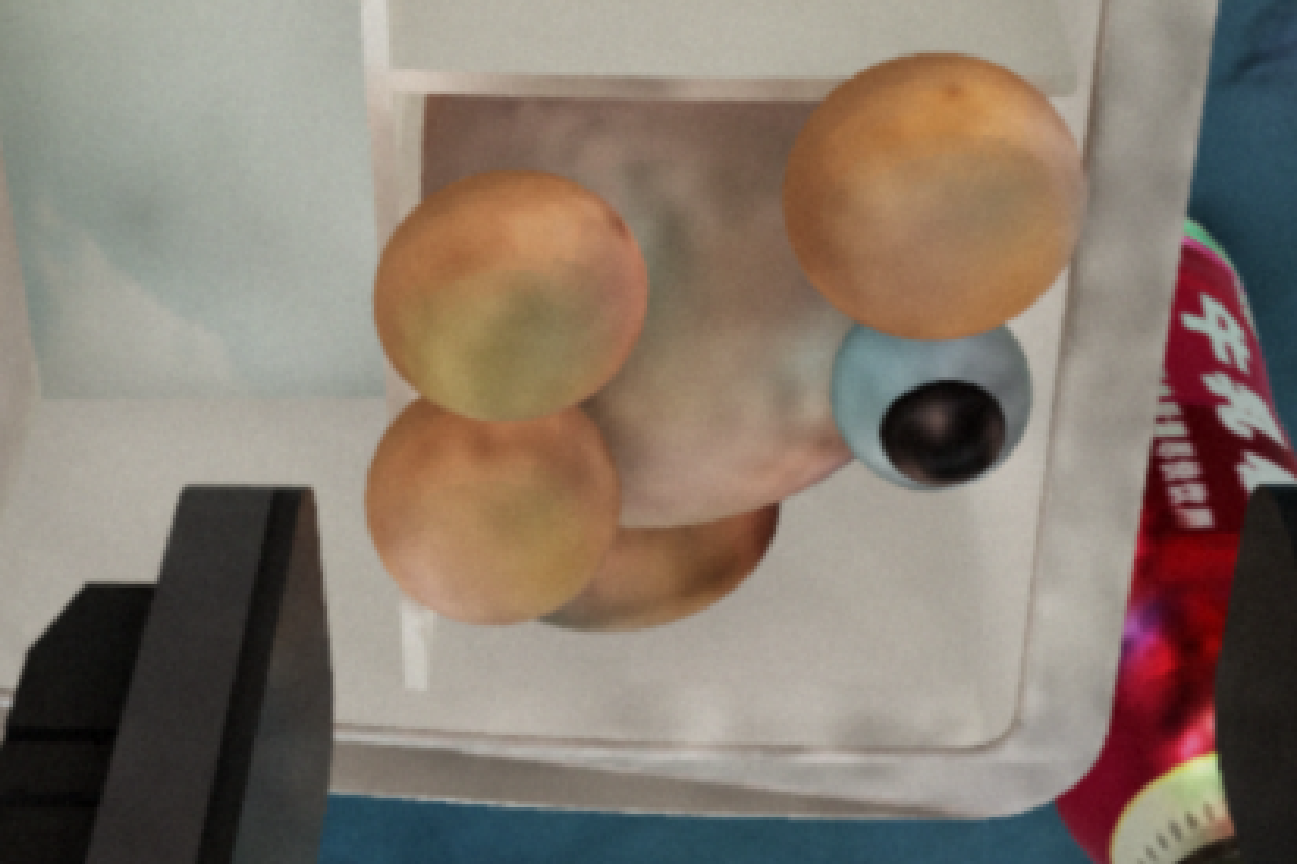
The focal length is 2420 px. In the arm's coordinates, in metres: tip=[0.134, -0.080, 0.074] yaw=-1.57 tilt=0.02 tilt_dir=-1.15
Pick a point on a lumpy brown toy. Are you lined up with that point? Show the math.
Lumpy brown toy: pixel (733, 328)
Going straight down, the gripper lands at: (743, 222)
Offset right in the image ≈ -0.001 m
Offset up in the image ≈ -0.007 m
Image right, in the arm's axes = (cos(yaw), sin(yaw)) = (cos(-1.57), sin(-1.57)) = (0.001, -1.000)
Image up, in the arm's axes = (-sin(yaw), cos(yaw)) = (1.000, 0.001)
Move = offset right · image right + offset up · image up = -0.001 · (0.001, -1.000) + (-0.007) · (1.000, 0.001) = (-0.007, 0.001) m
Target = tip + move = (0.134, -0.080) + (-0.007, 0.001) = (0.127, -0.079) m
Length of the move = √((-0.007)² + 0.001²) = 0.007 m
Lined up (within 0.02 m)? 0.007 < 0.02, so yes
